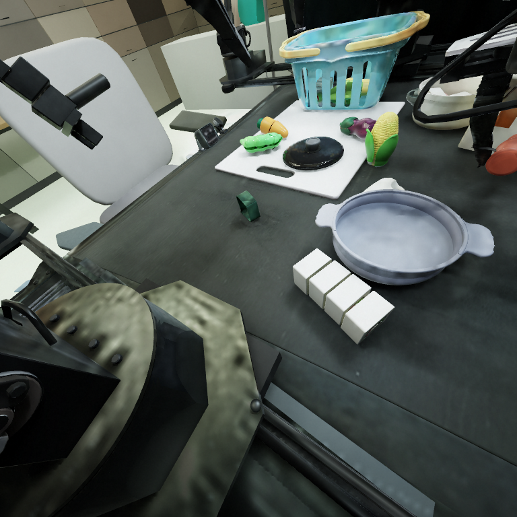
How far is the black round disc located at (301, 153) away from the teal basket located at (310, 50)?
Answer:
220 millimetres
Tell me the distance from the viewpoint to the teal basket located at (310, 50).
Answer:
423 millimetres
